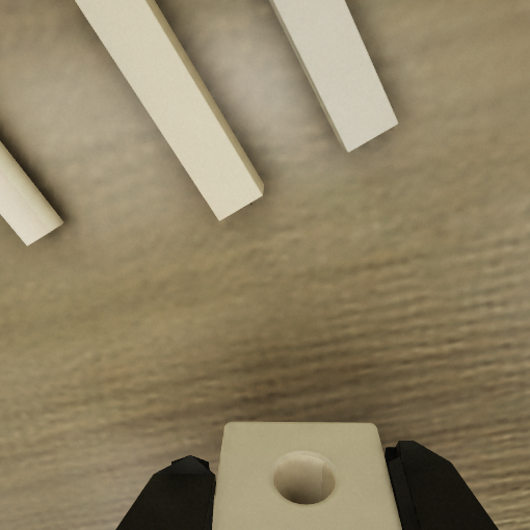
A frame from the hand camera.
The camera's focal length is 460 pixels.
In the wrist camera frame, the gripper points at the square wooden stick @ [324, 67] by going up.
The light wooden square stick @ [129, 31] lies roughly 89 mm from the fingertips.
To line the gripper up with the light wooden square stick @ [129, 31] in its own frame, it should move 28 mm left and 83 mm up.
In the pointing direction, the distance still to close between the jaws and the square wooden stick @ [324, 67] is 20 mm.
